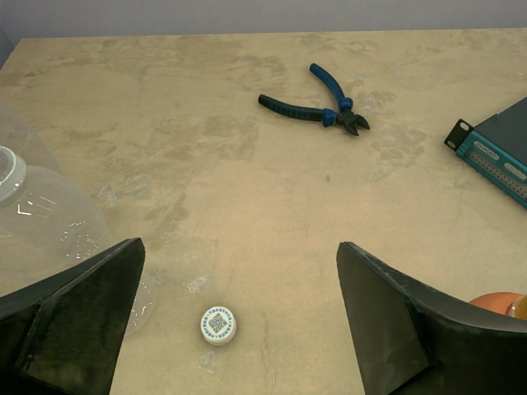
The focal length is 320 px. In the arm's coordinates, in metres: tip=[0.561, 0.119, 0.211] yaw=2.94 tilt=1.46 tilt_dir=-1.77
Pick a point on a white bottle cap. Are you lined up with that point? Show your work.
White bottle cap: at (213, 326)
Spot straight below the gripper: (249, 326)
Gap right in the picture ≈ -0.029 m
Gap up in the picture ≈ -0.003 m
Picture right, in the arm's axes = (cos(yaw), sin(yaw)) = (cos(2.94), sin(2.94)) = (-0.980, 0.200)
Picture up, in the arm's axes = (-sin(yaw), cos(yaw)) = (-0.200, -0.980)
Move = gap right * picture right + gap up * picture up = -0.029 * (-0.980, 0.200) + (-0.003) * (-0.200, -0.980) = (0.029, -0.003) m
New position = tip + move = (0.561, 0.119) + (0.029, -0.003) = (0.590, 0.116) m
Distance to move = sqrt(0.029^2 + (-0.003)^2) = 0.029 m
Lined up (within 0.02 m)? 0.029 >= 0.02, so no
